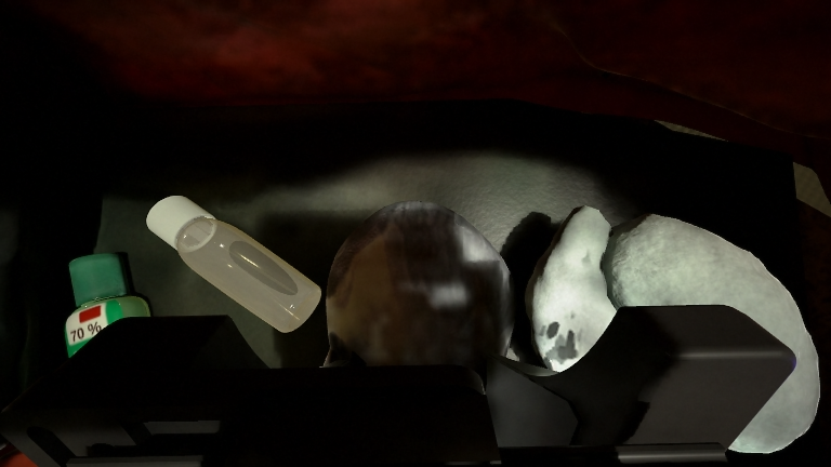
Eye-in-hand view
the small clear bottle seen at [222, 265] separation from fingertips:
0.10 m.
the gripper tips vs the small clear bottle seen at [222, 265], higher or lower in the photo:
Lower.
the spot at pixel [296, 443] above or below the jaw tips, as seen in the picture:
Below.
